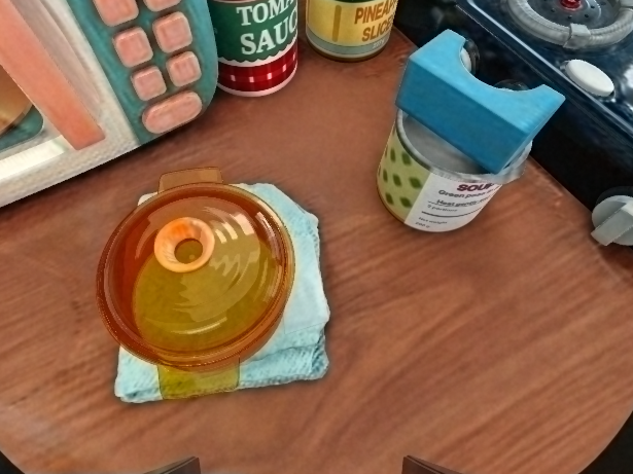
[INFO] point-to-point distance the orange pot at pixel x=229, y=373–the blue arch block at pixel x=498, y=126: 15 cm
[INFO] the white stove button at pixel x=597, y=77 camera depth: 24 cm
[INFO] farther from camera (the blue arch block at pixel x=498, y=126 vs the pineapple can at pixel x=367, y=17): the pineapple can
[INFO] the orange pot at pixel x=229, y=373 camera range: 15 cm
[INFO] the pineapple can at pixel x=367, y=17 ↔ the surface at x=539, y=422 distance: 26 cm
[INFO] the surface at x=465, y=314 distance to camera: 22 cm
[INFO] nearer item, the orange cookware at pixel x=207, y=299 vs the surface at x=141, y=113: the orange cookware at pixel x=207, y=299
